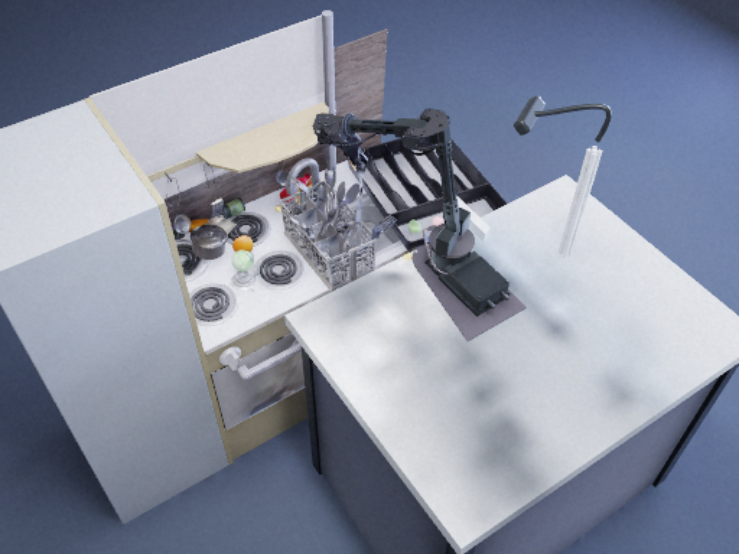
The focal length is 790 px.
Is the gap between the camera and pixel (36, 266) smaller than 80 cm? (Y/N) N
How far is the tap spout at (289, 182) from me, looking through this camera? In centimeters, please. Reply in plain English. The camera sees the tap spout at (289, 182) at a depth of 196 cm.
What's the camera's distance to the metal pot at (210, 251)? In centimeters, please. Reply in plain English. The metal pot at (210, 251) appears at a camera distance of 196 cm.
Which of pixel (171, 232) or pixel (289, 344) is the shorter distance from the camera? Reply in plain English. Between pixel (171, 232) and pixel (289, 344), the one more in the foreground is pixel (171, 232).
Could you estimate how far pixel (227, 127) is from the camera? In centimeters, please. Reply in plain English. From where the picture was taken, pixel (227, 127) is about 192 cm away.
